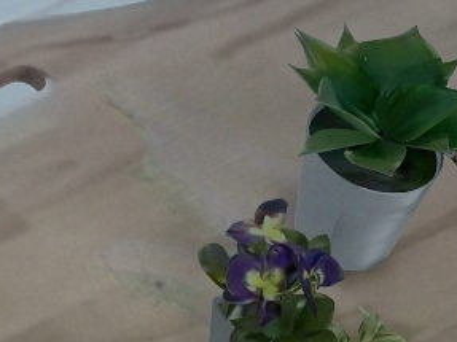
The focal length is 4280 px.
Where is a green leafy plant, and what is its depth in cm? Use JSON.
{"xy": [351, 136], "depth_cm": 324.2}
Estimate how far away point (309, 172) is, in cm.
324.8
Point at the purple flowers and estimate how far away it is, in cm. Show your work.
Location: (252, 304)
Edges: (210, 324), (340, 267)
Size in pixels = sqrt((340 - 210)^2 + (324 - 267)^2) = 142 px
True size: about 10.9 cm
Distance from the camera = focal length * true size / size in pixels = 4280 * 10.9 / 142 = 328.5 cm
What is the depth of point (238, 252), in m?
3.081
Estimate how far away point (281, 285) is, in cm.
307.3
